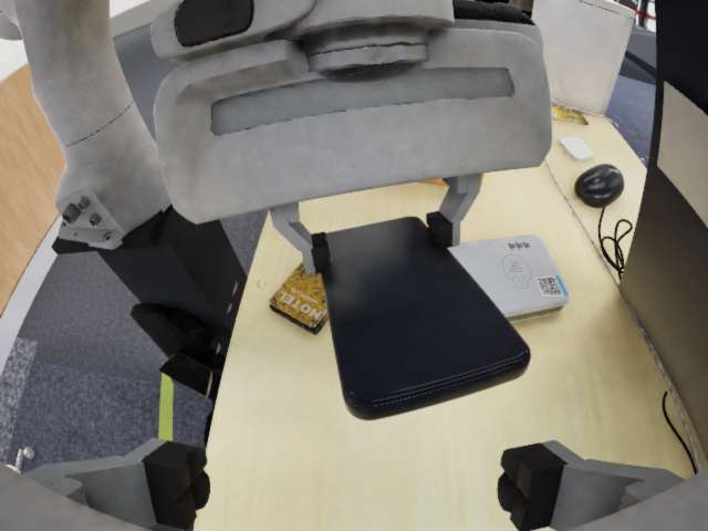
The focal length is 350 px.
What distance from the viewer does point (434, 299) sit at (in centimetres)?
15.0

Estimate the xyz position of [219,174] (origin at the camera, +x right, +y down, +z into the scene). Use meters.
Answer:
(-0.059, -0.040, 0.143)

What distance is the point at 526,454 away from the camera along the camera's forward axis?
0.068 meters

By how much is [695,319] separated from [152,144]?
57.8 cm

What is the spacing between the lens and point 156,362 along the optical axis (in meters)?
1.072

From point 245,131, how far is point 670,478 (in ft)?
0.577

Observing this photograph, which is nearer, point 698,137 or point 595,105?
point 698,137

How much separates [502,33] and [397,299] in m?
0.137

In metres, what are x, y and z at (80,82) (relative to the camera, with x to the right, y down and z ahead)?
(-0.282, -0.189, 0.246)

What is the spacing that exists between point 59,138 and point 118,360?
3.560 ft

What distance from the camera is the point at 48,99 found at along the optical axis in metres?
0.238

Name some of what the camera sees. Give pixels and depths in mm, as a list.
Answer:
- black computer mouse (605, 179): 370 mm

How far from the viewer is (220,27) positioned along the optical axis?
101mm

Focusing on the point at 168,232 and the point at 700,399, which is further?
the point at 168,232

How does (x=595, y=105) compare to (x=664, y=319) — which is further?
(x=595, y=105)

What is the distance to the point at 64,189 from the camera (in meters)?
0.340

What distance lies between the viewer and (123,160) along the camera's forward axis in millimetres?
338

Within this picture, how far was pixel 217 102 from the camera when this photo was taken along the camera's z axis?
130 mm
